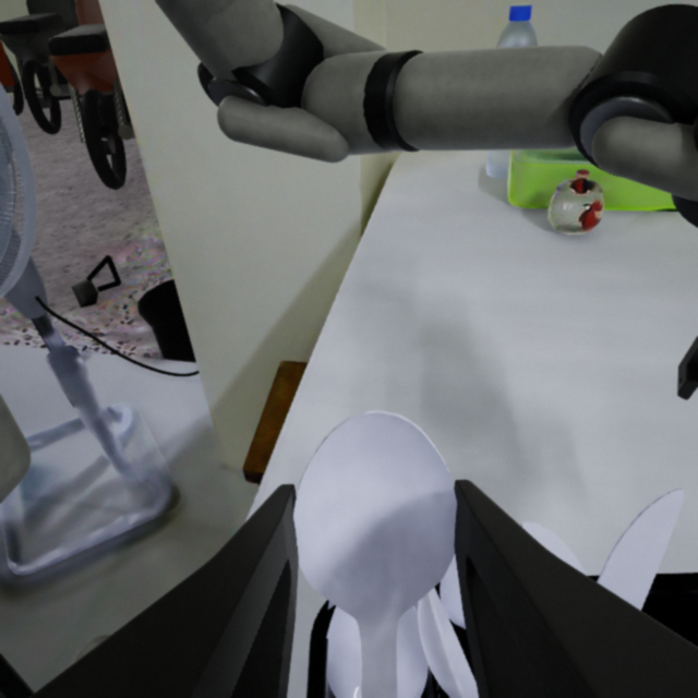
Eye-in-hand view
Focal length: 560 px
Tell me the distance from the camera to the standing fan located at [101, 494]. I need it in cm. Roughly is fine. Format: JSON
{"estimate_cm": 132}
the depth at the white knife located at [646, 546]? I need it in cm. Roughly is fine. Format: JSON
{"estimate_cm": 18}
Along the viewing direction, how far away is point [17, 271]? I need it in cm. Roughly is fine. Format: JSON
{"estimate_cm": 71}
